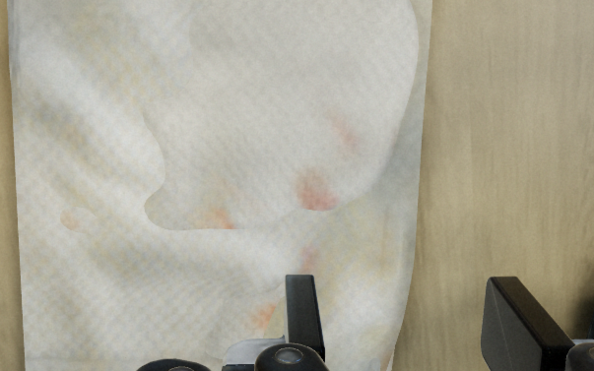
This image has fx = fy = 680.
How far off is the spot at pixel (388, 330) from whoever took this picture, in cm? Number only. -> 29.2
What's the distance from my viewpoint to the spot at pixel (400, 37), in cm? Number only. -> 26.0
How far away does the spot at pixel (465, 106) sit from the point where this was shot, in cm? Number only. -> 27.8
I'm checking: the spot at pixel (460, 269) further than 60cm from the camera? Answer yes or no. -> No.
